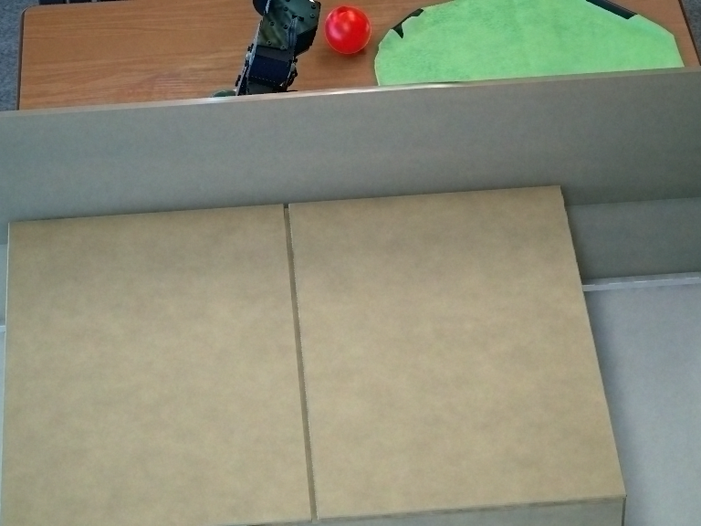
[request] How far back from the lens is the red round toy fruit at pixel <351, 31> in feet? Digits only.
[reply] 8.0
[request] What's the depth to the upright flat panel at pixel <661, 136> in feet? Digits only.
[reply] 7.4
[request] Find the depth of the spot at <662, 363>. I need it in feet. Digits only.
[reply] 7.6
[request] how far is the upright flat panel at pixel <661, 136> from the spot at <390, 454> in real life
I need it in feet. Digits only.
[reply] 1.4
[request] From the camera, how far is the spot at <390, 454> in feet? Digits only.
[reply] 6.7
